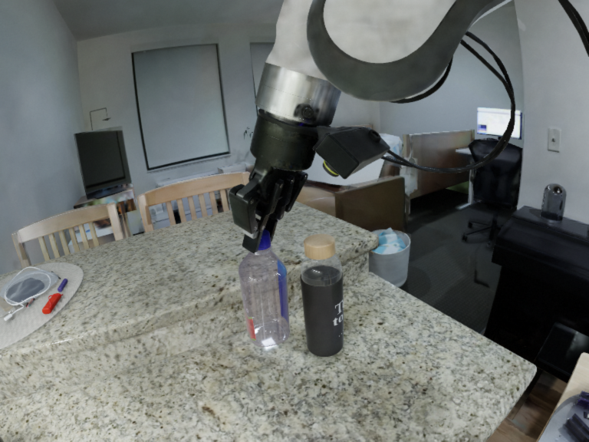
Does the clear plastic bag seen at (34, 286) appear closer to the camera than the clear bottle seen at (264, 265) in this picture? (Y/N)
N
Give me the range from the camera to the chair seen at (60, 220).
about 91.6cm
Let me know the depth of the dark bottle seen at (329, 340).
about 50.7cm
